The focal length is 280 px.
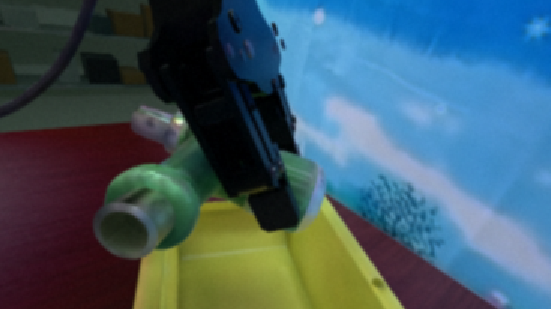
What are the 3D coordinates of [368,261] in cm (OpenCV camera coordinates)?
(5.4, 6.2, 15.3)

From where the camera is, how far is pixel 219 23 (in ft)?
0.280

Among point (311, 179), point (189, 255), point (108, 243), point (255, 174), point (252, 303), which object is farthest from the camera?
point (189, 255)

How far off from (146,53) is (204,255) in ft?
0.649

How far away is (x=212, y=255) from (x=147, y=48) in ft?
0.652

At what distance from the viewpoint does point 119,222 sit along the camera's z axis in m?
0.086

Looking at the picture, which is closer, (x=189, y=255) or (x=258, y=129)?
(x=258, y=129)

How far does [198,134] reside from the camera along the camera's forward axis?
9.5 cm

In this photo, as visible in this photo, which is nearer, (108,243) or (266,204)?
(108,243)

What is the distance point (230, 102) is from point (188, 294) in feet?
0.589

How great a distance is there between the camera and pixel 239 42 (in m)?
0.098

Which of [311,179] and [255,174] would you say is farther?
[311,179]

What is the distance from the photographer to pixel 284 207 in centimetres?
11.7

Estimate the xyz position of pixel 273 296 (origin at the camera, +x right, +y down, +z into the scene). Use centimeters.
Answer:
(-0.1, 11.3, 21.5)

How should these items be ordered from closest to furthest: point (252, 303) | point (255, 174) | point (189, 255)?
1. point (255, 174)
2. point (252, 303)
3. point (189, 255)

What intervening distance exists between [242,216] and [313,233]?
0.271ft

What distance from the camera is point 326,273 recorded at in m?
0.186

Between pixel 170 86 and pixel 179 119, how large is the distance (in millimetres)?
78

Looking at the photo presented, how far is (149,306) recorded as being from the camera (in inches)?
4.61

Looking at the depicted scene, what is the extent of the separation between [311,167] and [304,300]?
13.6 cm

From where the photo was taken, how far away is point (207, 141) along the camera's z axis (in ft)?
0.319

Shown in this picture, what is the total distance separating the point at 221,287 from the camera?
0.718 feet

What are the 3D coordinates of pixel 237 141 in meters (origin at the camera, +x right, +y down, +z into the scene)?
(-0.013, -0.004, 0.108)
